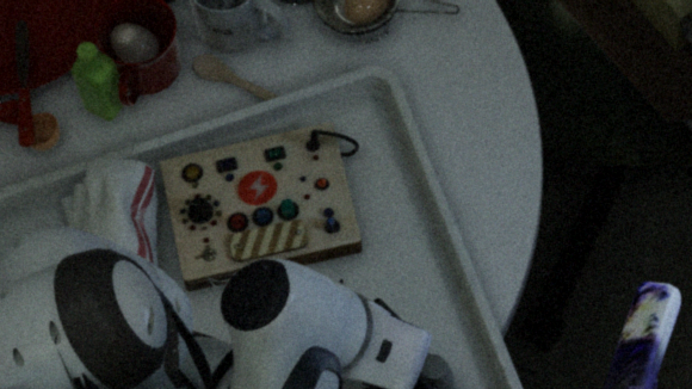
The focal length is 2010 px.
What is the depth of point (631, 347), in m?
1.65
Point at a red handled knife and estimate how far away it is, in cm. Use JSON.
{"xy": [23, 125], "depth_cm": 222.0}
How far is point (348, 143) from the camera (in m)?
2.22
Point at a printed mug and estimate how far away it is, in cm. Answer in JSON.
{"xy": [227, 32], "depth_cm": 223.6}
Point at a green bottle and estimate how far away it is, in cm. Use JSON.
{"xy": [99, 93], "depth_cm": 219.5}
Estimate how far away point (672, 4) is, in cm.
244.3
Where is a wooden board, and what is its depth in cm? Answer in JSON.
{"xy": [220, 235], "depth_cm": 215.0}
